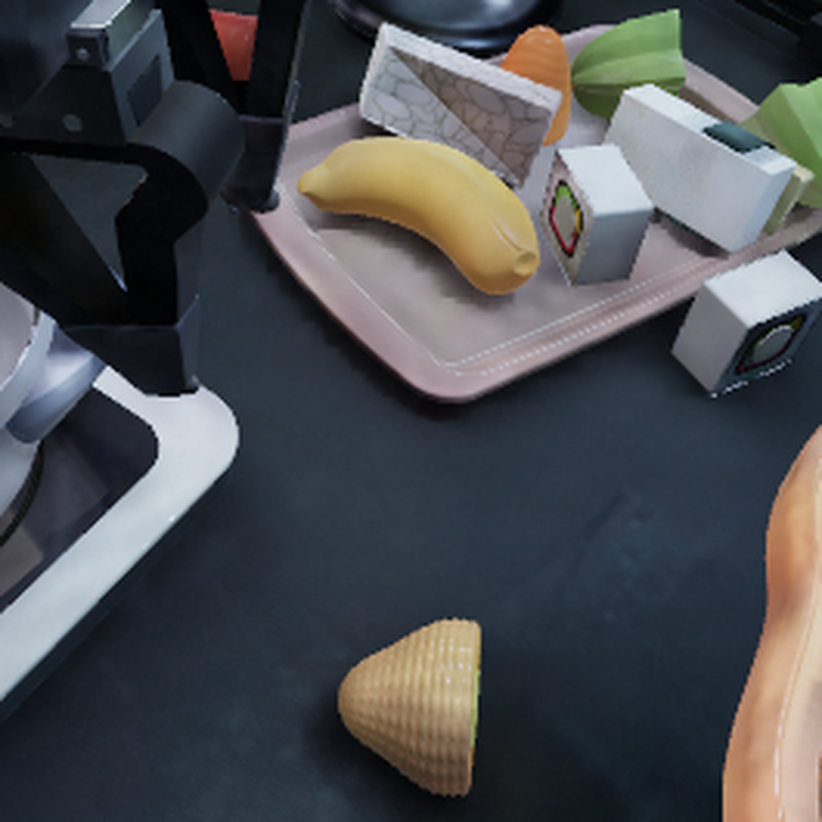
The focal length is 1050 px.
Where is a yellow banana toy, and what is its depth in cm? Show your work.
Location: (494, 224)
Endpoints: (333, 152), (539, 254)
Size in the image = √((539 - 333)² + (254 - 152)²) = 230 px
Physical size ≈ 8.6 cm
Depth = focal length × physical size / size in the image = 1050 × 8.6 / 230 = 39.3 cm
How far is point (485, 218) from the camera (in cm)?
36.1
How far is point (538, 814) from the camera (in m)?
0.26
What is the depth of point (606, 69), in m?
0.43
